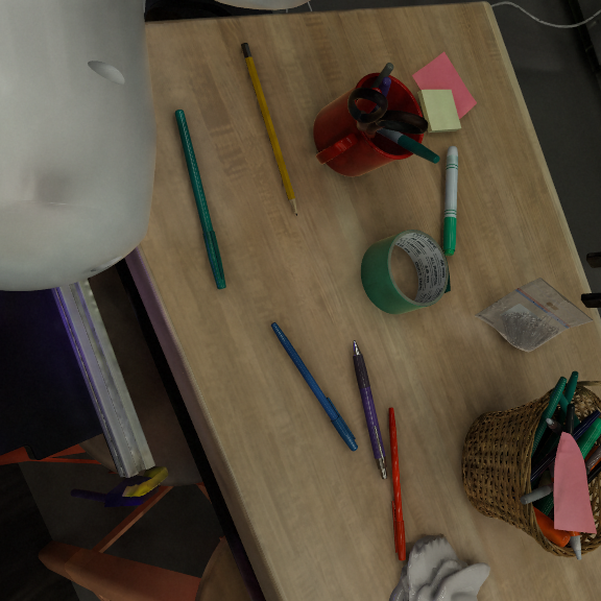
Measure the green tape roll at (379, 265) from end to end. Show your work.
Physical span ≈ 9.5 cm
Edges: (363, 286), (446, 258)
Apparent span = √((446 − 363)² + (286 − 258)²) = 88 px
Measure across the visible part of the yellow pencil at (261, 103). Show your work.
Physical span ≈ 17.6 cm
Edges: (243, 42), (296, 215)
Apparent span = √((296 − 243)² + (215 − 42)²) = 181 px
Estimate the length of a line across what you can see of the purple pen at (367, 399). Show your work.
Physical span ≈ 14.3 cm
Edges: (354, 340), (384, 478)
Apparent span = √((384 − 354)² + (478 − 340)²) = 141 px
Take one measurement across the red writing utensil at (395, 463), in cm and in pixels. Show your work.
Physical span ≈ 15.2 cm
Edges: (391, 407), (402, 560)
Apparent span = √((402 − 391)² + (560 − 407)²) = 153 px
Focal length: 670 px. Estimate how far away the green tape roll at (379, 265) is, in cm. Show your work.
Distance from the camera = focal length × physical span / apparent span = 670 × 9.5 / 88 = 72.3 cm
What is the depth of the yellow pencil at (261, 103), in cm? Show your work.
Distance from the camera = focal length × physical span / apparent span = 670 × 17.6 / 181 = 65.1 cm
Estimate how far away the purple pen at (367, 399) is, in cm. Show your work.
Distance from the camera = focal length × physical span / apparent span = 670 × 14.3 / 141 = 68.0 cm
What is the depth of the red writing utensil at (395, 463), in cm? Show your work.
Distance from the camera = focal length × physical span / apparent span = 670 × 15.2 / 153 = 66.6 cm
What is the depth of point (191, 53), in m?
0.625
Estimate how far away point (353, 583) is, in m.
0.639
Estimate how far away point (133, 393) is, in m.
0.821
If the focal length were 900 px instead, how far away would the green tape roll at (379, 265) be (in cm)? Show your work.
Distance from the camera = focal length × physical span / apparent span = 900 × 9.5 / 88 = 97.2 cm
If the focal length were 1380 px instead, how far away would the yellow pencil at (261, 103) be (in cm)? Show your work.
Distance from the camera = focal length × physical span / apparent span = 1380 × 17.6 / 181 = 134.2 cm
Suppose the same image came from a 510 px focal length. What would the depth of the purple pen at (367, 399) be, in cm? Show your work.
Distance from the camera = focal length × physical span / apparent span = 510 × 14.3 / 141 = 51.7 cm
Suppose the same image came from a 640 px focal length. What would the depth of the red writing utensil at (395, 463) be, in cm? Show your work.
Distance from the camera = focal length × physical span / apparent span = 640 × 15.2 / 153 = 63.6 cm
